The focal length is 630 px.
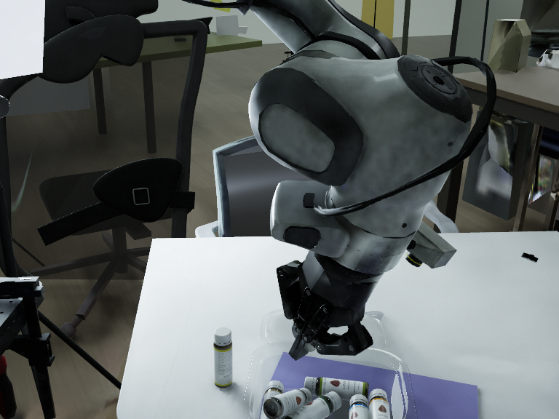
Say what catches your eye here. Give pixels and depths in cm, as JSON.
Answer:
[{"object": "white bottle", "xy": [226, 354], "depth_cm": 77.3}]

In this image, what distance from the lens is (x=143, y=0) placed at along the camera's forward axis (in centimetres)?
200.3

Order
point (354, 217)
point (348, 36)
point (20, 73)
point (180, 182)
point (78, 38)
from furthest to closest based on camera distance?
point (180, 182)
point (78, 38)
point (20, 73)
point (348, 36)
point (354, 217)

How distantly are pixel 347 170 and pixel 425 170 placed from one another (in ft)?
0.203

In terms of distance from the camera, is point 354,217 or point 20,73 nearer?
point 354,217

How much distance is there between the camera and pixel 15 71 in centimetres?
145.2

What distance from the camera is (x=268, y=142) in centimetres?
52.1

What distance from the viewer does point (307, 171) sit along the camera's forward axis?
51.1 centimetres

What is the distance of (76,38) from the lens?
6.174 ft

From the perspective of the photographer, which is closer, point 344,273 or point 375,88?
point 375,88

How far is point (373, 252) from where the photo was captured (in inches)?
21.20

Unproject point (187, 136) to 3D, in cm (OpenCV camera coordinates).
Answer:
(-30.9, -24.6, 211.6)

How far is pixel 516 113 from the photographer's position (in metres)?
2.123

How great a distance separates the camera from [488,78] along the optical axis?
1.575 ft

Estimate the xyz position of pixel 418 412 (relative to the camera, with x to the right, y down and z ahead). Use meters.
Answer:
(0.169, 0.245, 0.756)

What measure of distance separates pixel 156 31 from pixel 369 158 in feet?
5.541

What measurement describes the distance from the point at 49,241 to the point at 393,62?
1.657 meters

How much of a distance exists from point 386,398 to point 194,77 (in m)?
1.588
